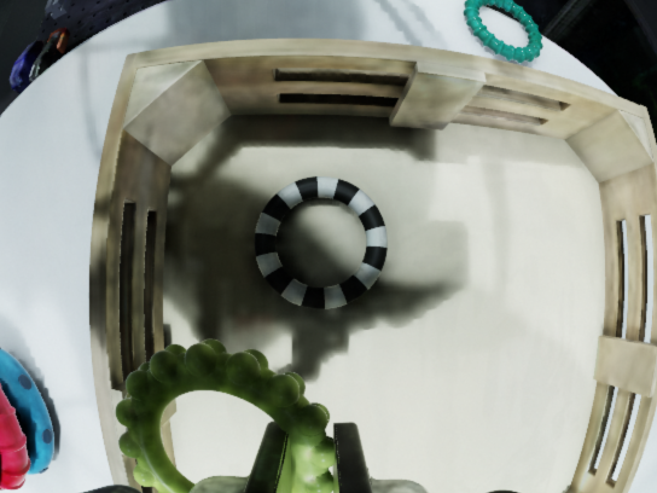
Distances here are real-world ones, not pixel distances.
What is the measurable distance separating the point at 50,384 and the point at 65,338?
0.040 meters

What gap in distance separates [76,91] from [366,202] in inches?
8.04

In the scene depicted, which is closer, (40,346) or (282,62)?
(282,62)

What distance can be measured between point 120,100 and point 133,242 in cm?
5.9

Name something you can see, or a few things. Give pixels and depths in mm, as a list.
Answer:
- lime green ring [312,419]: 75 mm

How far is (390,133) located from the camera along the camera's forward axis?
15.9 cm

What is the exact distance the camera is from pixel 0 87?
258 millimetres

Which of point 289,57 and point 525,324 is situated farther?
point 525,324

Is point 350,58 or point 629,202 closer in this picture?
point 350,58

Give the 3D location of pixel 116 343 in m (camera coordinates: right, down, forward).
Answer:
(-0.080, 0.039, 0.103)

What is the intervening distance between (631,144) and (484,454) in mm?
196

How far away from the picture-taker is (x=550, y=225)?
160 mm

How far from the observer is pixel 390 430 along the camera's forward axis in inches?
5.87

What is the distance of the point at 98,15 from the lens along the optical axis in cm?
25.5

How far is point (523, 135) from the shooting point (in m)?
0.163

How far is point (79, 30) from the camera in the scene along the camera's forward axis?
253mm

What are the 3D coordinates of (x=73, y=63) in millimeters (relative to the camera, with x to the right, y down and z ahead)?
(-184, -127, 156)

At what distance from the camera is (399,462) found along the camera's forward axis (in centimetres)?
14.8
